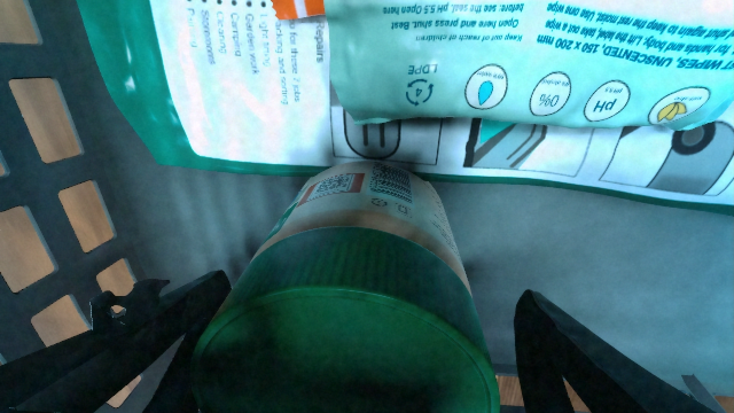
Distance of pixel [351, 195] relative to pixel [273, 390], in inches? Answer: 1.9
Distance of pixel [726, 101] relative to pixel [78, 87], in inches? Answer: 8.2
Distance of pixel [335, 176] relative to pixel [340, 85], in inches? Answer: 1.1
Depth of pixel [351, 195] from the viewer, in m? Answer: 0.085
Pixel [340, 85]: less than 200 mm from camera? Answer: yep
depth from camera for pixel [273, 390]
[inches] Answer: 2.6
